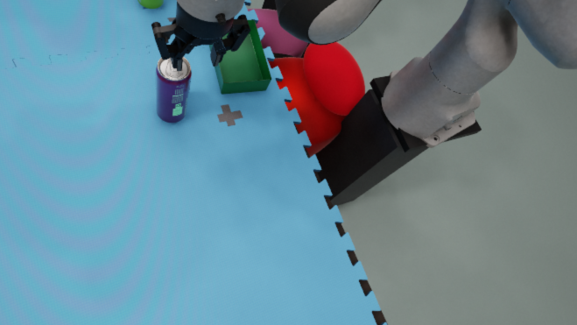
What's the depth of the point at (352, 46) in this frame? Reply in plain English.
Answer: Its depth is about 1553 millimetres.
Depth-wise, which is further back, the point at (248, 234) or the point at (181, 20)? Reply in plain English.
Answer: I'd go with the point at (248, 234).
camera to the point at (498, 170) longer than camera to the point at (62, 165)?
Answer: yes
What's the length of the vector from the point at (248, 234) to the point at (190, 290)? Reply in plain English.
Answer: Approximately 137 millimetres.
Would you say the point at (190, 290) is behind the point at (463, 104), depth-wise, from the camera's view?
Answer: no
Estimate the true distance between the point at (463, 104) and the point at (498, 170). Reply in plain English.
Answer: Somewhere around 899 millimetres.
